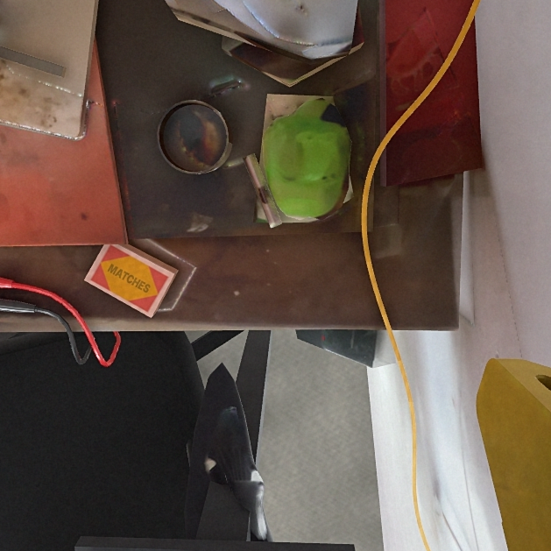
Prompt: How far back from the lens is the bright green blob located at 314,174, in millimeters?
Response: It's 342 millimeters away.

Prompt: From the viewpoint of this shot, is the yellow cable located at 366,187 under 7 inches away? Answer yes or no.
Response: no

